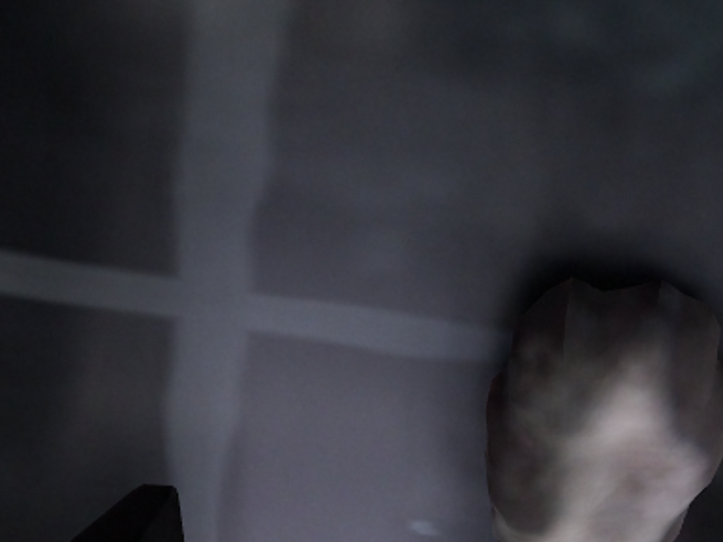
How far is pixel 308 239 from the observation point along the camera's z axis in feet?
0.435

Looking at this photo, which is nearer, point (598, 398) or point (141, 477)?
point (598, 398)

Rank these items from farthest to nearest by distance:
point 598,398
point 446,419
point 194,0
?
point 446,419 → point 598,398 → point 194,0

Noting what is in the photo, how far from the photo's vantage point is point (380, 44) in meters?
0.110

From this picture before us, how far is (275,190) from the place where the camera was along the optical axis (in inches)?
5.00

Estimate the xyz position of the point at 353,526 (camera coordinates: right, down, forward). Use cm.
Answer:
(-0.1, 3.4, 18.5)

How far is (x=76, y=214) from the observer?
5.24 inches

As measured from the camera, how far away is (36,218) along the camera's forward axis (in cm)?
13.4

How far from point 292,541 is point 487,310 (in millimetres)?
65

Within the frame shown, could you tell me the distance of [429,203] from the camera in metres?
0.126

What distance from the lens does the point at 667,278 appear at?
0.434ft

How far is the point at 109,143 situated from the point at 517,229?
38mm

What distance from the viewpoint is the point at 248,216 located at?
13.1 centimetres

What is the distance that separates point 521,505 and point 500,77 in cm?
5.6

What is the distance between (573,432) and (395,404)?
2.8cm

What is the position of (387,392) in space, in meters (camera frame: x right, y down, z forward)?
(0.003, 0.014, 0.155)

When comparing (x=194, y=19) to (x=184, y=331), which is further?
(x=184, y=331)
